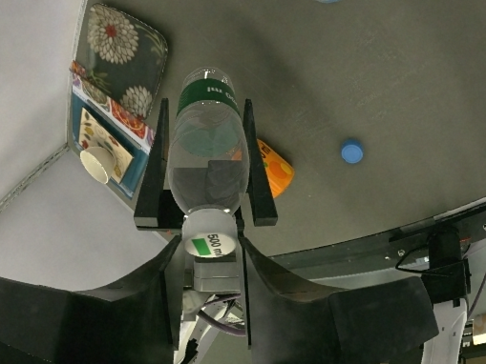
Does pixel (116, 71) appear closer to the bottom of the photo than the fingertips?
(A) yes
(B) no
(B) no
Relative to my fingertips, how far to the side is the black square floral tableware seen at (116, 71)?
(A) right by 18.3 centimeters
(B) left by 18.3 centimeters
(B) left by 18.3 centimeters
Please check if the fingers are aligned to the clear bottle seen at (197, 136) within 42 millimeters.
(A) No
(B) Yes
(B) Yes
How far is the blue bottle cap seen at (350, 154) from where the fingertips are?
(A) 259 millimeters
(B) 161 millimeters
(A) 259 millimeters
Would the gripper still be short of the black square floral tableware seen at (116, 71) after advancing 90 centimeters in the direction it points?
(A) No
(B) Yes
(A) No
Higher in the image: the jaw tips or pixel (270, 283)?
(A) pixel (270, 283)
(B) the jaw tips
(B) the jaw tips
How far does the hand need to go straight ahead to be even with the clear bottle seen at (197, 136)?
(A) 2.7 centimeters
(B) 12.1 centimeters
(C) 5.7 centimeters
(C) 5.7 centimeters
